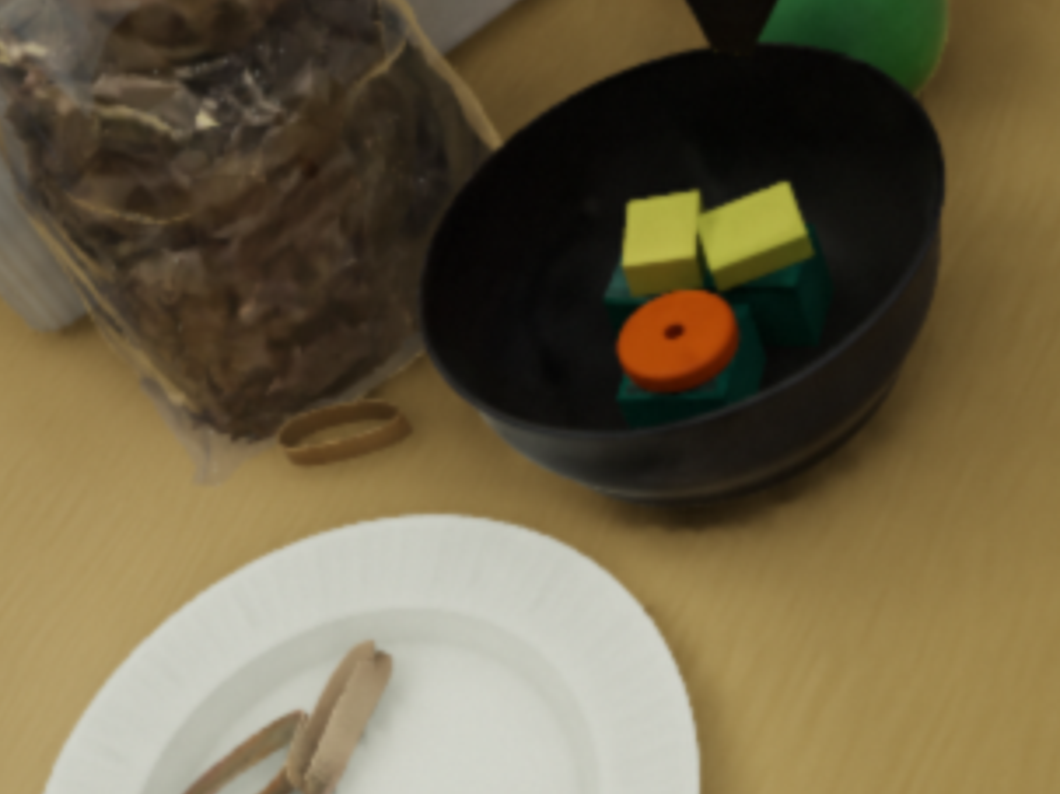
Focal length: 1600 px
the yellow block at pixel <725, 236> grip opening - 3 centimeters
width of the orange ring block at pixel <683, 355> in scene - 4 centimeters
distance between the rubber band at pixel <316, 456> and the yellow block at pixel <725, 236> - 18 centimeters
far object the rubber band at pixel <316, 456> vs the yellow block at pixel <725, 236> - The rubber band
